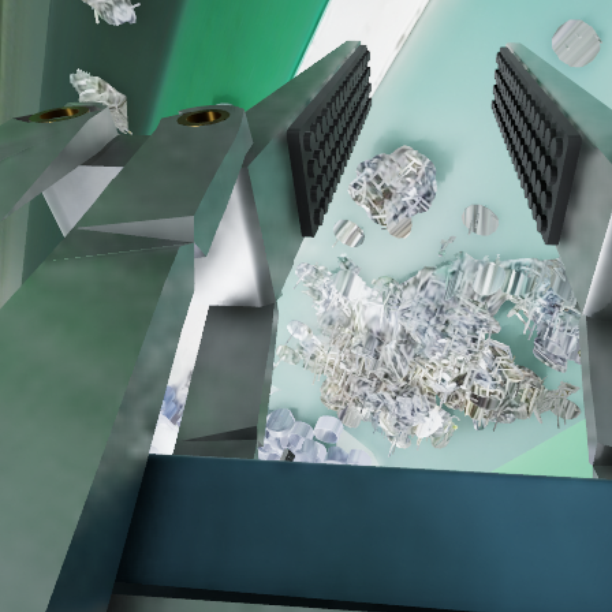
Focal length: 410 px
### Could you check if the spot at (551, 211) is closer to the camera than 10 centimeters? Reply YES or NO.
YES.

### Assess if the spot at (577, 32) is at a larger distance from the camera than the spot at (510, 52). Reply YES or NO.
YES.

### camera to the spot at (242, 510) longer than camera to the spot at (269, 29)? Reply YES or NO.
NO.

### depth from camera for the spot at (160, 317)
2.8 centimeters.

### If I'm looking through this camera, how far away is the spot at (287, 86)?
7.4 centimeters.

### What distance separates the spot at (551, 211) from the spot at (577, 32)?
18.8 centimeters.

